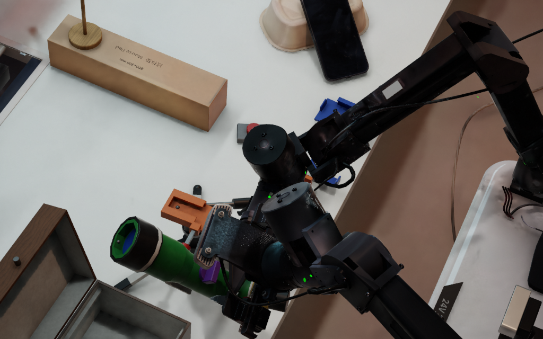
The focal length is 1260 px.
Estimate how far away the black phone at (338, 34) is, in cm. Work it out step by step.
Physical size: about 8.1 cm
Edges: (313, 43), (357, 29)
Size in the image = sqrt((357 - 313)^2 + (43 - 29)^2) = 46 px
Depth = focal length * physical size / size in the image = 1260 * 8.1 / 46 = 221.9 cm
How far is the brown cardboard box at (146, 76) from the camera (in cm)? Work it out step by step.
Physical size: about 30.7 cm
Edges: (49, 36), (224, 108)
Size in the image = sqrt((224 - 49)^2 + (108 - 36)^2) = 189 px
Depth = focal length * physical size / size in the image = 1260 * 30.7 / 189 = 204.7 cm
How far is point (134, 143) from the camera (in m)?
2.005
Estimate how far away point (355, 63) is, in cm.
211.5
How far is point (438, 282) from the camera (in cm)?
189.8
